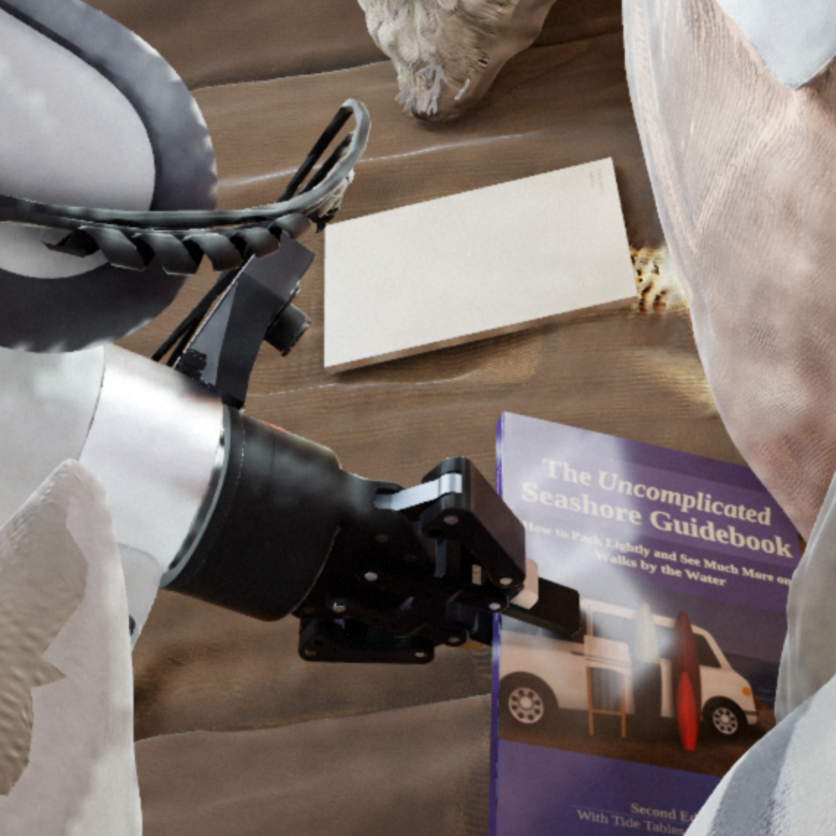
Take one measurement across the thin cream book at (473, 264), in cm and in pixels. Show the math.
Real size ≈ 18.6 cm
Edges: (324, 299), (625, 230)
Size in pixels = √((625 - 324)² + (299 - 230)²) = 309 px
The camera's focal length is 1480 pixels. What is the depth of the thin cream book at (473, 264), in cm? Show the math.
Distance = focal length · real size / size in pixels = 1480 · 18.6 / 309 = 89.1 cm
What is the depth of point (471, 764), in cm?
70.4
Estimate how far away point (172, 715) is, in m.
0.788
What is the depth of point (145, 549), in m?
0.534
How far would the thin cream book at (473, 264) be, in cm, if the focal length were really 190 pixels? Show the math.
Distance = focal length · real size / size in pixels = 190 · 18.6 / 309 = 11.4 cm
